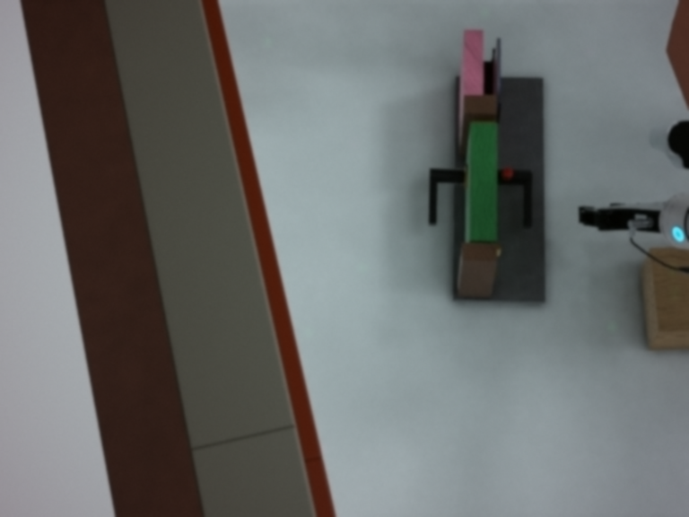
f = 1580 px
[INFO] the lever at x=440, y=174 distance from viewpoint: 1.83 m
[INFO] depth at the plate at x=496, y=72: 1.83 m
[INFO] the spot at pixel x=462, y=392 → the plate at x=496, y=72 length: 0.37 m
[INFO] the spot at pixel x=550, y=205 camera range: 1.89 m
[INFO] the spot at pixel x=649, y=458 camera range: 1.78 m
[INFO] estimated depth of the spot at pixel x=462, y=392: 1.81 m
